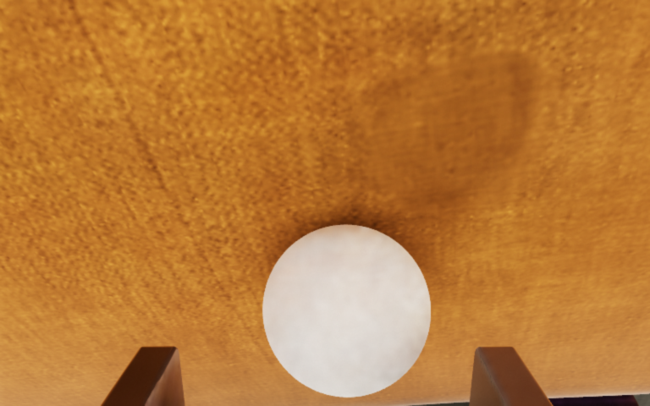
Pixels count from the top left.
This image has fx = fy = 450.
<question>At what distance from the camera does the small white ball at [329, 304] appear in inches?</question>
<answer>3.3</answer>
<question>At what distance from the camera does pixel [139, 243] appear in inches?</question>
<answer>4.5</answer>
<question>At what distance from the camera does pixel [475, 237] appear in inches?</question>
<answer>4.4</answer>
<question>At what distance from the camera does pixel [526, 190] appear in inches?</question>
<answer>4.0</answer>
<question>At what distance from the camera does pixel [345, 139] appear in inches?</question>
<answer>3.7</answer>
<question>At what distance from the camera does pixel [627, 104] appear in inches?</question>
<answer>3.5</answer>
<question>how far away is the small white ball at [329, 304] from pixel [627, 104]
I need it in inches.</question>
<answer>2.8</answer>
